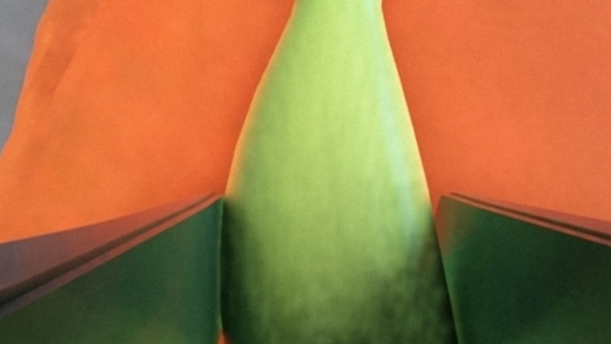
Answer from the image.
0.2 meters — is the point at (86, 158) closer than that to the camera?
yep
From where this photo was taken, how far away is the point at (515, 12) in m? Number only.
0.121
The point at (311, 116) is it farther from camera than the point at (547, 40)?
nope
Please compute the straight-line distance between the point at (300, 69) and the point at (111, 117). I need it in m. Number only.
0.047
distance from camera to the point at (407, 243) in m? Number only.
0.072
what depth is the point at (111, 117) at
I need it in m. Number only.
0.109
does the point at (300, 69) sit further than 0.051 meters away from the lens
yep
